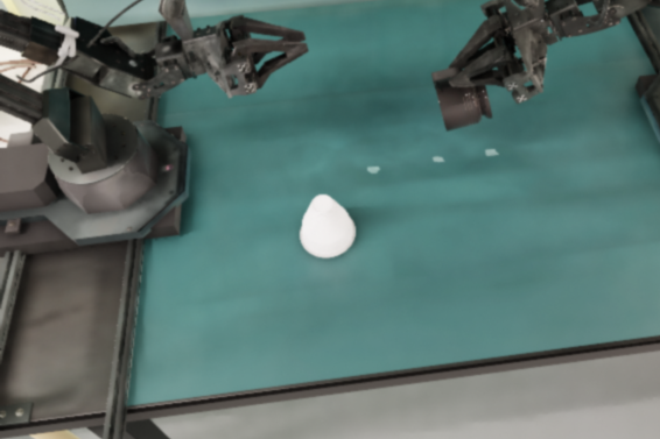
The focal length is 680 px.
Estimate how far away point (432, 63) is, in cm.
118.6
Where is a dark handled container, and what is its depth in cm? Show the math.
Pixel: (458, 104)
Endpoints: (438, 102), (486, 90)
Size in the image = √((486 − 438)² + (102 − 90)²) = 49 px
Physical size ≈ 6.6 cm
Depth = focal length × physical size / size in the image = 680 × 6.6 / 49 = 91.6 cm
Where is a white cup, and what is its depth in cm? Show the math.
Pixel: (321, 226)
Endpoints: (314, 256), (340, 204)
Size in the image = √((340 − 314)² + (256 − 204)²) = 58 px
Physical size ≈ 8.3 cm
Depth = focal length × physical size / size in the image = 680 × 8.3 / 58 = 97.3 cm
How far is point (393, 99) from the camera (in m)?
1.137
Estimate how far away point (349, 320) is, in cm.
89.6
